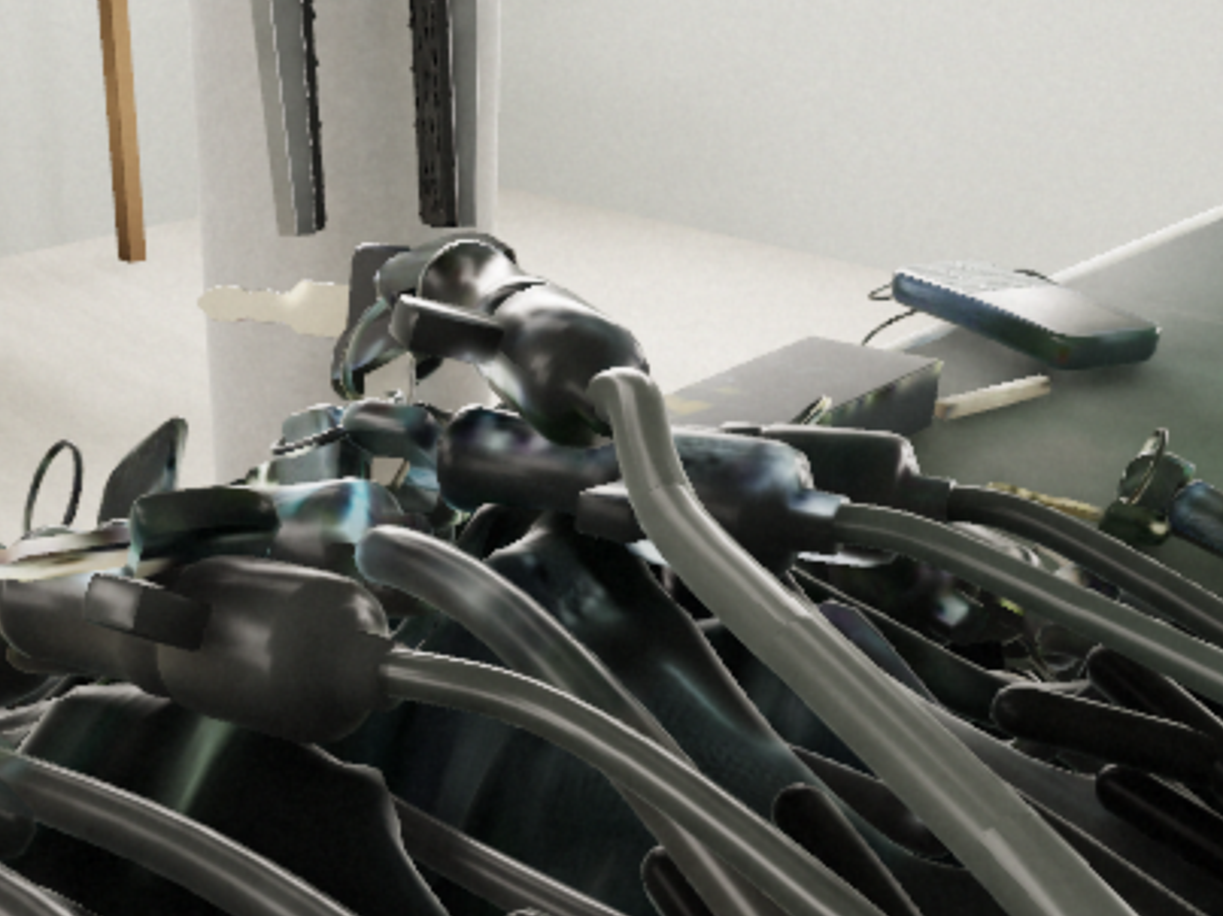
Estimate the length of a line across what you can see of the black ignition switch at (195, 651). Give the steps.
Real size ≈ 1.9 cm
Opposite edges: (182, 706), (219, 555)
Size in the image = √((219 - 182)² + (706 - 555)²) = 155 px
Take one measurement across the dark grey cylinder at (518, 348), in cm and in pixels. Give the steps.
Real size ≈ 1.8 cm
Opposite edges: (492, 390), (558, 288)
Size in the image = √((558 - 492)² + (390 - 288)²) = 121 px
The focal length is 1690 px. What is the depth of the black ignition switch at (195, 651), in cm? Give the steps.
Distance from the camera = focal length × real size / size in the image = 1690 × 1.9 / 155 = 20.7 cm
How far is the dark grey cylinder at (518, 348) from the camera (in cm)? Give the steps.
Distance from the camera = focal length × real size / size in the image = 1690 × 1.8 / 121 = 25.1 cm
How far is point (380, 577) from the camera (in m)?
0.240
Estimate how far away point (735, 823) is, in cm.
16.7
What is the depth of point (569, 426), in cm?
24.0
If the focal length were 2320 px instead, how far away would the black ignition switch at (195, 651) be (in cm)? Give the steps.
Distance from the camera = focal length × real size / size in the image = 2320 × 1.9 / 155 = 28.4 cm
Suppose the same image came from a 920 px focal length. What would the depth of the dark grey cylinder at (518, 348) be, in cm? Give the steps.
Distance from the camera = focal length × real size / size in the image = 920 × 1.8 / 121 = 13.7 cm
